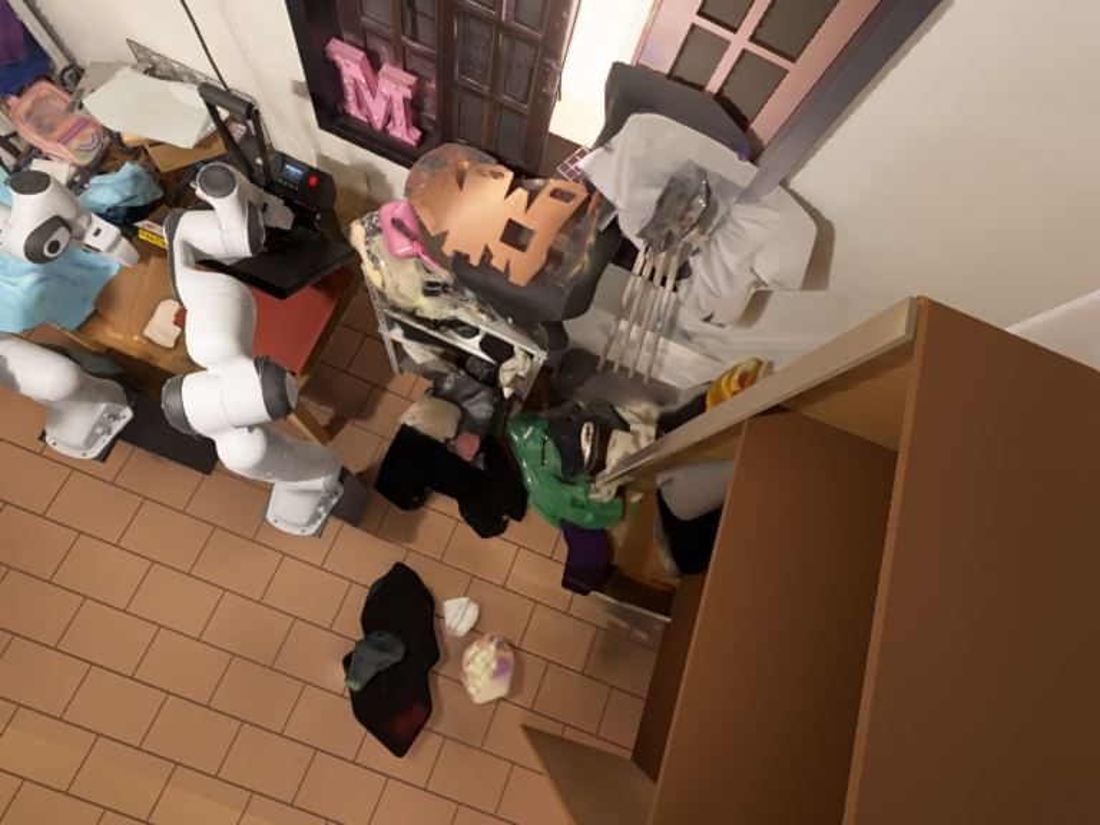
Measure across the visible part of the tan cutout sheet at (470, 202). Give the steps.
Actual span ≈ 36.8 cm
Edge pixels: (426, 184), (554, 236)
Span in pixels = √((554 - 426)² + (236 - 184)²) = 138 px
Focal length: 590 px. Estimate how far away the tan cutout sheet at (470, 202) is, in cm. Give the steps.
Distance from the camera = focal length · actual span / span in pixels = 590 · 36.8 / 138 = 157.3 cm
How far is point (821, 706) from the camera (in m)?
1.185
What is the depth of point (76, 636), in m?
2.116
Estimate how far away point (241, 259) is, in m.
1.438
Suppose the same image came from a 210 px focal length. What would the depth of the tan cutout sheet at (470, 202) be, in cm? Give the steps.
Distance from the camera = focal length · actual span / span in pixels = 210 · 36.8 / 138 = 56.0 cm
